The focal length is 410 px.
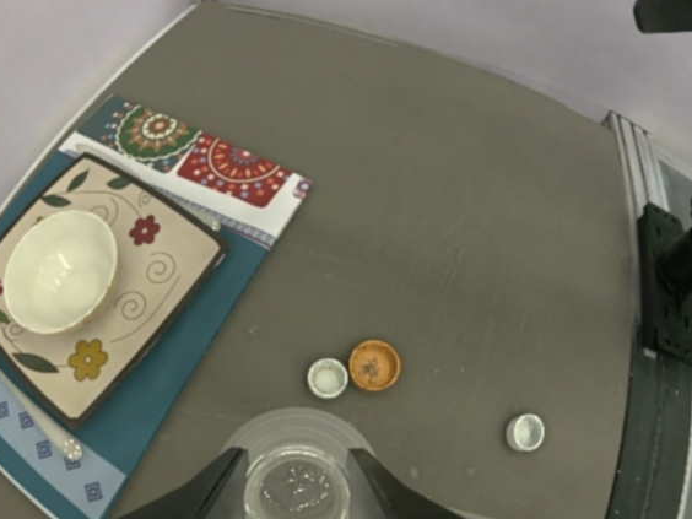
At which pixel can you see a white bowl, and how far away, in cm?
[79, 271], 31.0 cm

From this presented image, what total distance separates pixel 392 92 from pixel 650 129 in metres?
0.475

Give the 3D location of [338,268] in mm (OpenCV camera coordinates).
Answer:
(-7, 8, 365)

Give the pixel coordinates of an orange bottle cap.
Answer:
(372, 373)

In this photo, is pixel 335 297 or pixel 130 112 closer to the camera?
pixel 335 297

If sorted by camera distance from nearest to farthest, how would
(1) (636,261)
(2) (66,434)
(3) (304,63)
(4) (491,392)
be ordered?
(2) (66,434), (4) (491,392), (1) (636,261), (3) (304,63)

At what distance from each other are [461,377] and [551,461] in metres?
0.120

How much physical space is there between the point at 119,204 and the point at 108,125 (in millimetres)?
136

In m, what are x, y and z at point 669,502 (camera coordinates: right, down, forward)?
(0.351, 0.248, 0.281)

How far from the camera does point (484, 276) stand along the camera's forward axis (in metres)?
0.380

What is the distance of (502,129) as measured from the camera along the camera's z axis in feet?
1.591

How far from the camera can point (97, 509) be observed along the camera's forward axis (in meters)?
0.233

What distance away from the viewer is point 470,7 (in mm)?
516

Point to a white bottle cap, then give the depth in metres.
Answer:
(331, 382), 0.315 metres

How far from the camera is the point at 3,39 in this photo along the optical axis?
293mm

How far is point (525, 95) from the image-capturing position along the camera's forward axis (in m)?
0.532

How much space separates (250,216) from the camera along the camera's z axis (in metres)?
0.374

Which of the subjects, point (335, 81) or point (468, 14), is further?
point (468, 14)

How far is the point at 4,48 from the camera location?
30.0 cm

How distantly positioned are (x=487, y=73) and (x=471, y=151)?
7.32 inches
